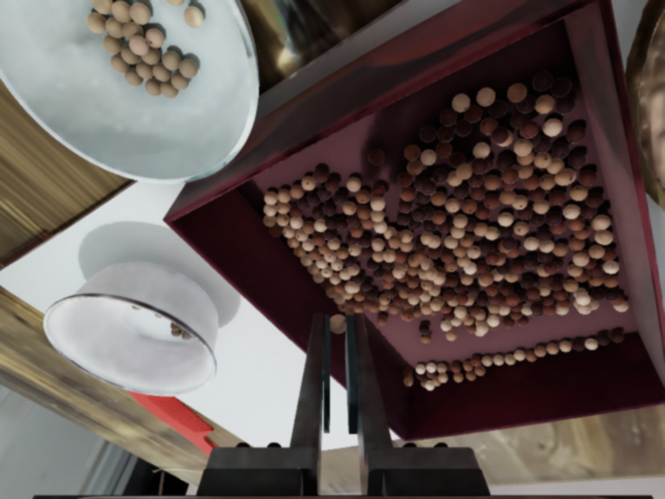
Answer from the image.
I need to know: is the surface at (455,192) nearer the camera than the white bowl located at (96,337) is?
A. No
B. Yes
B
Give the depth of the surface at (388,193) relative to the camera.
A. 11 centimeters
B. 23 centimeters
B
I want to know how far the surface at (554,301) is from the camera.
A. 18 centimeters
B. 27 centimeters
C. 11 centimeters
B
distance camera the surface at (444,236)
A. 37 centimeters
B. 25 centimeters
B
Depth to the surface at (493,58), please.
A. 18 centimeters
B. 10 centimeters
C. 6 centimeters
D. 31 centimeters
A
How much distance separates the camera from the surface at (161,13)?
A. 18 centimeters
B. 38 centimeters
A
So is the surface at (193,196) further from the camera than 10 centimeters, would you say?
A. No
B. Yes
B
